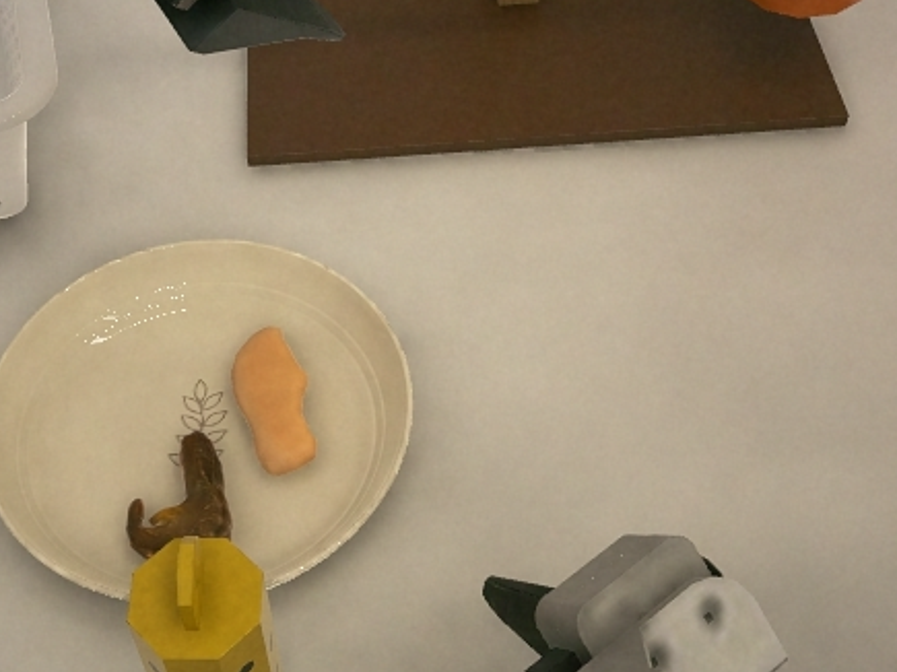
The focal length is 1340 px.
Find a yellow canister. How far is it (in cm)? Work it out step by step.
Location: (198, 602)
Opposite edges: (140, 655), (274, 629)
Span in the image = sqrt((274 - 140)^2 + (655 - 629)^2) = 136 px
Actual span ≈ 4.9 cm
Distance from the camera = focal length * actual span / span in the image = 1340 * 4.9 / 136 = 48.3 cm
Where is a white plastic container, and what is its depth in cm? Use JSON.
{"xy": [34, 54], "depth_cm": 66.7}
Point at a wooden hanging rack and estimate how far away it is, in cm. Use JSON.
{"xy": [390, 56], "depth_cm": 79.1}
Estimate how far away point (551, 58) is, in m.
0.778
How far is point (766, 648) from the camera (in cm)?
35.0
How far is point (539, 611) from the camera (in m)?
0.360
